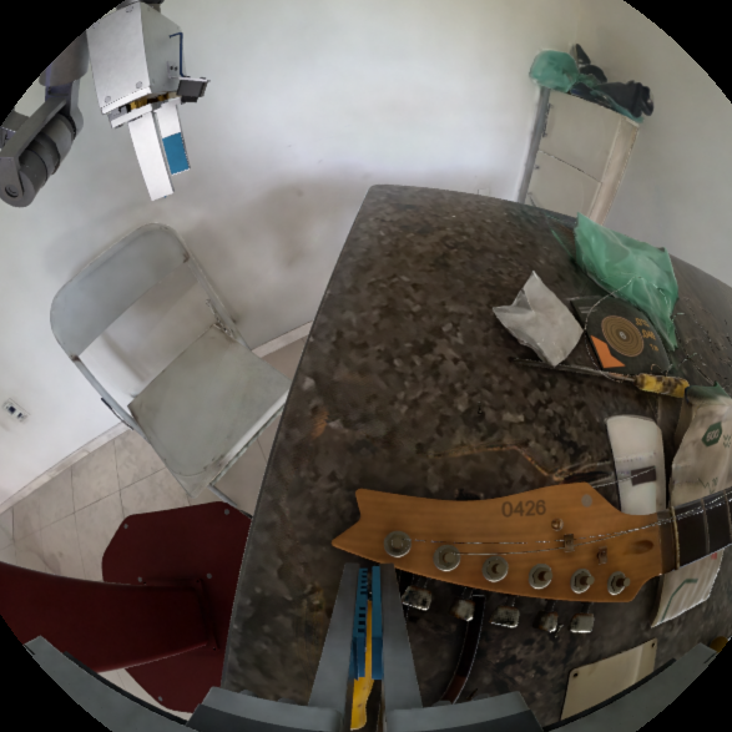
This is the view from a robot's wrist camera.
Of the two, pixel (x=343, y=353) and the guitar near (x=479, y=551), the one nearest the camera is the guitar near (x=479, y=551).
The distance between the lens and the crumpled whitish sheet near (x=554, y=324) is 248mm.
Relative to the camera, the folding chair near (x=228, y=409) sits at a depth of 612mm.
The estimated depth of the green plastic bag near (x=616, y=248) from the camera is 280mm.
The depth of pixel (x=397, y=186) is 472mm.
